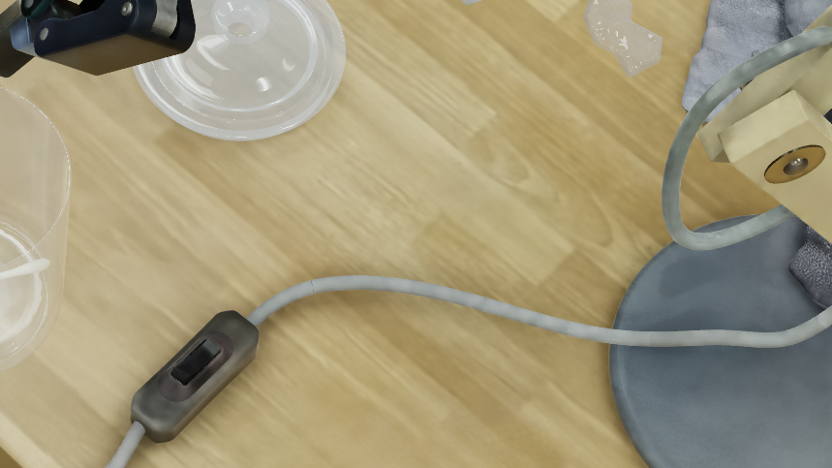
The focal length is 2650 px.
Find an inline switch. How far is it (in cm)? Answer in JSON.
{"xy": [204, 371], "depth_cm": 105.2}
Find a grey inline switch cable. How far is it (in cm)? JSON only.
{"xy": [124, 456], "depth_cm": 104.6}
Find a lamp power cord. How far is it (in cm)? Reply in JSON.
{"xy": [759, 341], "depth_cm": 102.8}
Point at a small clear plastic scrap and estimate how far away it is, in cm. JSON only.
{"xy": [603, 28], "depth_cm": 117.5}
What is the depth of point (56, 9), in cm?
95.4
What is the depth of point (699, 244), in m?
0.91
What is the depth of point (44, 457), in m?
1.05
